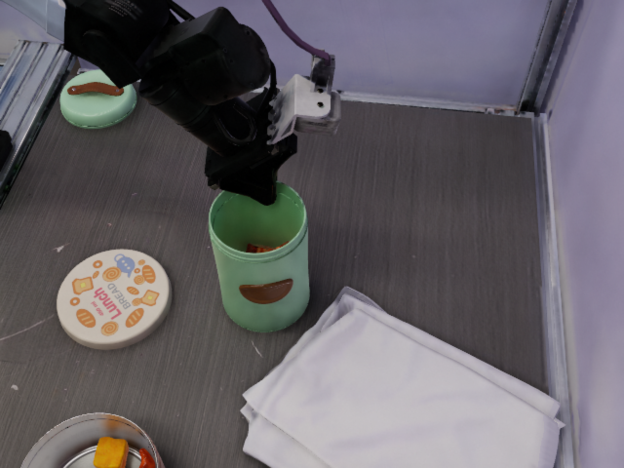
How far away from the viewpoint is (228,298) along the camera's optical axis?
828 millimetres

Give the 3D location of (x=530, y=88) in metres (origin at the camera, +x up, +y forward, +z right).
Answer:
(0.217, 1.075, 0.325)

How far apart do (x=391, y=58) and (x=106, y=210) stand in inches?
18.94

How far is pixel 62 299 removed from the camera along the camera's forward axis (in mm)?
866

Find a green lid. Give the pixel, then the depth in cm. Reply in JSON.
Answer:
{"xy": [88, 97], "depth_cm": 106.9}

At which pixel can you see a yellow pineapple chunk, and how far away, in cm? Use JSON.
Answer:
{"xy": [113, 448], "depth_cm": 74.0}

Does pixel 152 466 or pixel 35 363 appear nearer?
pixel 152 466

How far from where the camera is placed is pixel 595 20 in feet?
2.94

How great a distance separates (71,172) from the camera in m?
1.01

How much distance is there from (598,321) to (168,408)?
0.47 meters

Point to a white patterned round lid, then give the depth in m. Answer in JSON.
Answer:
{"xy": [112, 314], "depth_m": 0.853}

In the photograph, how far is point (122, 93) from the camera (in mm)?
1069

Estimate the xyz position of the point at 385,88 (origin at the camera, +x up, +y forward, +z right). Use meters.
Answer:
(0.233, 1.155, 0.117)

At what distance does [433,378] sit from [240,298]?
9.09 inches

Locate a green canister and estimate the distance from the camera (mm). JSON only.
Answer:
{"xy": [267, 282], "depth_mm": 770}

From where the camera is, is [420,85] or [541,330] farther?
[420,85]

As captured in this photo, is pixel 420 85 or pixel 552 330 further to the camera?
pixel 420 85

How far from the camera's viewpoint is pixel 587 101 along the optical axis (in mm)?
890

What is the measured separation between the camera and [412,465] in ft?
2.43

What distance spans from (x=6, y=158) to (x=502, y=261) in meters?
0.70

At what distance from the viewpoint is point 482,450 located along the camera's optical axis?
75.0 cm
